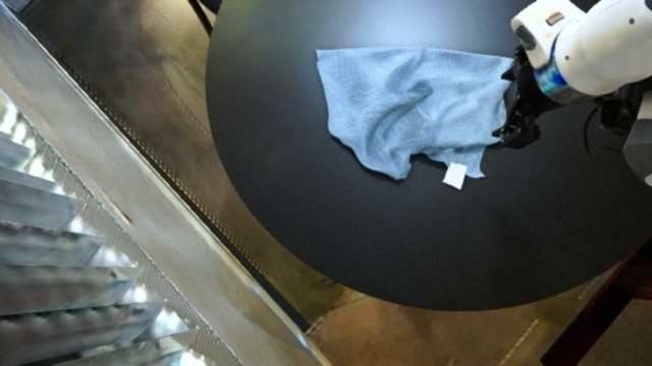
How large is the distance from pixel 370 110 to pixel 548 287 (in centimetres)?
48.3

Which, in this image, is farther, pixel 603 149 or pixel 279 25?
pixel 279 25

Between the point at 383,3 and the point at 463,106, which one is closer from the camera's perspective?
the point at 463,106

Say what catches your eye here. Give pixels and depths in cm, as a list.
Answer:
- blue cloth (426, 118): 91.8 cm

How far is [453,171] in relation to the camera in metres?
0.905

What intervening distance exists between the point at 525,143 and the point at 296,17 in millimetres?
635

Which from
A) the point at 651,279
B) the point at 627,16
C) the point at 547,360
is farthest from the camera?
the point at 547,360

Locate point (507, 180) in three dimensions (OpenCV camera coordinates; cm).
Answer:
(36.1, -0.5, 89.6)

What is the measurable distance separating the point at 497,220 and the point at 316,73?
493 mm

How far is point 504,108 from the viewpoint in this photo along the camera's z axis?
91.1 cm

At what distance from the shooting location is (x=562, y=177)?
882mm

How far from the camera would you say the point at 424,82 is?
955mm

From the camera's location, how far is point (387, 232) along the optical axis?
35.73 inches

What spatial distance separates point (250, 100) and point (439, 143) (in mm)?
427

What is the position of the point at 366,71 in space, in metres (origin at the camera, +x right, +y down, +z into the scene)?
(0.086, -0.240, 0.969)

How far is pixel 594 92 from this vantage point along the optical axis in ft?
1.570

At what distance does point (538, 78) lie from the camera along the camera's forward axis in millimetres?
525

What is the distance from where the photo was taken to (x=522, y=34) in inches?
20.52
